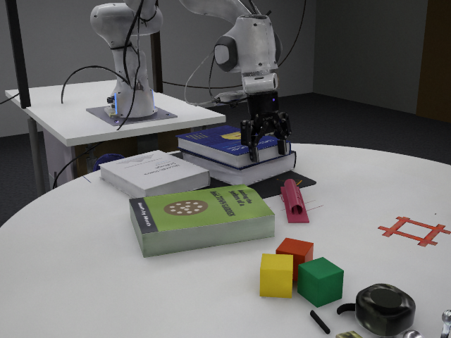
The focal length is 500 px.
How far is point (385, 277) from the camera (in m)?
0.827
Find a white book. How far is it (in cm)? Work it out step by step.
Position in the image: (141, 178)
Opposite edges: (102, 180), (201, 167)
Apparent size = √((201 - 102)² + (180 - 167)²) = 100 px
Real size ≈ 25.9 cm
Distance = focal length · real size / apparent size = 500 · 25.9 / 100 = 129.5 cm
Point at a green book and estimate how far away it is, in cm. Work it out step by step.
Position in the image: (161, 217)
Opposite edges: (134, 228), (271, 210)
Apparent size = √((271 - 134)² + (228 - 210)²) = 138 px
Real size ≈ 26.5 cm
Distance = focal length · real size / apparent size = 500 · 26.5 / 138 = 96.0 cm
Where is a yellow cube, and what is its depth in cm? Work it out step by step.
Position in the image: (278, 279)
Opposite edges: (275, 297), (277, 254)
Apparent size = √((277 - 275)² + (297 - 254)²) = 43 px
Real size ≈ 6.7 cm
Distance = focal length · real size / apparent size = 500 · 6.7 / 43 = 77.9 cm
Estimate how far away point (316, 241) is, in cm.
95.4
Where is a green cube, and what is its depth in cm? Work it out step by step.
Position in the image: (327, 285)
Opposite edges: (320, 257), (320, 306)
Apparent size = 306 - 257 = 49 px
Real size ≈ 7.7 cm
Distance = focal length · real size / apparent size = 500 · 7.7 / 49 = 78.6 cm
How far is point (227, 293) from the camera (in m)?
0.789
